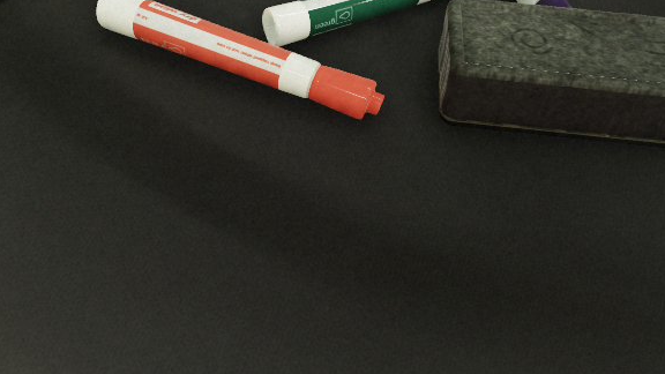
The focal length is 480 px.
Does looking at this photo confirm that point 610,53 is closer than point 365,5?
Yes

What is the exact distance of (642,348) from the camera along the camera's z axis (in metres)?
0.15

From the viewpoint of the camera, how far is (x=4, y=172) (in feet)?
0.56

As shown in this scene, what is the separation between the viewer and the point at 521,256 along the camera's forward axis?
0.17 m

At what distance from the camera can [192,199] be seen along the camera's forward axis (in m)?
0.18

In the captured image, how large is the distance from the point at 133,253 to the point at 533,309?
0.14 m

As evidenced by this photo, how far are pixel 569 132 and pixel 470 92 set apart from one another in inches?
1.87

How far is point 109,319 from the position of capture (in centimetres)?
15.4

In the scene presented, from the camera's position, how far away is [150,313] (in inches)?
6.15

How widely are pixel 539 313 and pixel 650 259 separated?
49 mm

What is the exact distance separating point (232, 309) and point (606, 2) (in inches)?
10.12

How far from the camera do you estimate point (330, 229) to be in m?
0.17

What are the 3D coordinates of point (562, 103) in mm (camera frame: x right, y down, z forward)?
(90, -33, 183)

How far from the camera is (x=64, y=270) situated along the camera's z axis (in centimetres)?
16.0

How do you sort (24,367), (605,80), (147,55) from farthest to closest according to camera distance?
(147,55) → (605,80) → (24,367)

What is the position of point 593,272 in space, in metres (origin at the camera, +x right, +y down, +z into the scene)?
(0.094, 0.031, 0.168)

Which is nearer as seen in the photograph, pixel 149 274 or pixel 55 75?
pixel 149 274
